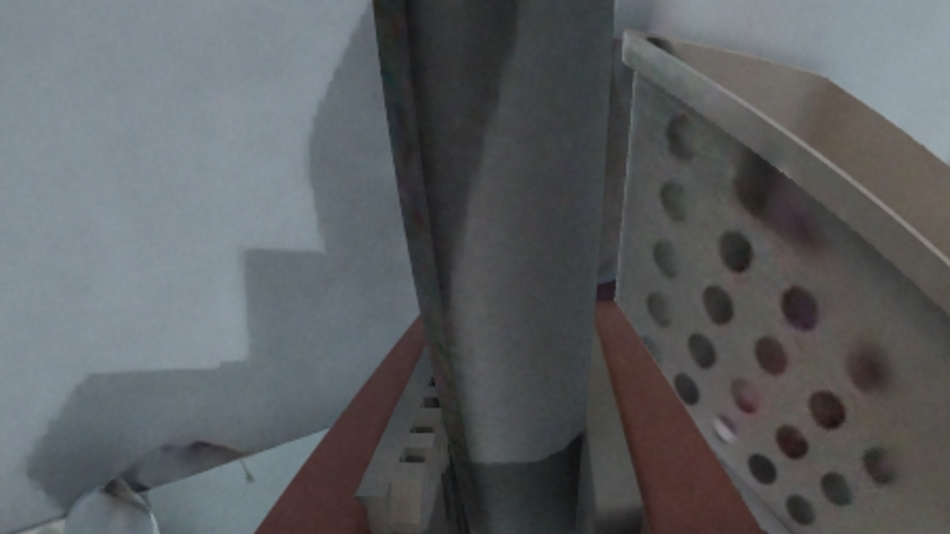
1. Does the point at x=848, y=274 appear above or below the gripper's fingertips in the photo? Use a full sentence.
The point at x=848, y=274 appears above the gripper's fingertips in the photo.
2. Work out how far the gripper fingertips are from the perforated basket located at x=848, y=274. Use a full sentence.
The Euclidean distance from the gripper fingertips to the perforated basket is 100 millimetres.
